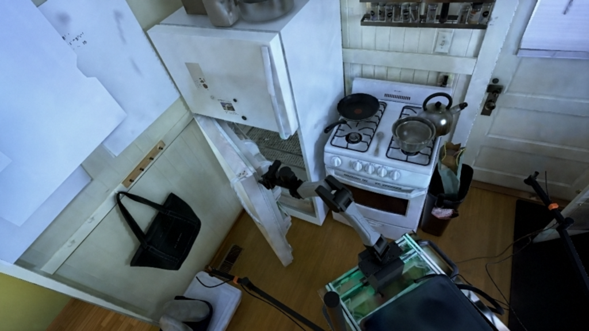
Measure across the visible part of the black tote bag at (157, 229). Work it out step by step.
True size: about 39.9 cm
Edge pixels: (157, 268), (158, 204)
Size in the image = sqrt((158 - 157)^2 + (268 - 204)^2) = 64 px
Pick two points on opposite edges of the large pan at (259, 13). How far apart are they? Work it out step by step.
True size: about 21.9 cm
Edge pixels: (240, 11), (290, 11)
Size in the image = 290 - 240 = 50 px
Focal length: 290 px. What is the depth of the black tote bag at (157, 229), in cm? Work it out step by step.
Depth = focal length * true size / size in the image = 290 * 39.9 / 64 = 180.8 cm
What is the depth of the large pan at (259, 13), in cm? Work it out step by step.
Depth = focal length * true size / size in the image = 290 * 21.9 / 50 = 127.0 cm
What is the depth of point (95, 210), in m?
1.457
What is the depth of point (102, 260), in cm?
155.8
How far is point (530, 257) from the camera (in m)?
2.009
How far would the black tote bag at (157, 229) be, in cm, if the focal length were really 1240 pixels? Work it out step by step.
Depth = focal length * true size / size in the image = 1240 * 39.9 / 64 = 773.1 cm
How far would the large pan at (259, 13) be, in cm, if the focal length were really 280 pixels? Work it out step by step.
Depth = focal length * true size / size in the image = 280 * 21.9 / 50 = 122.6 cm
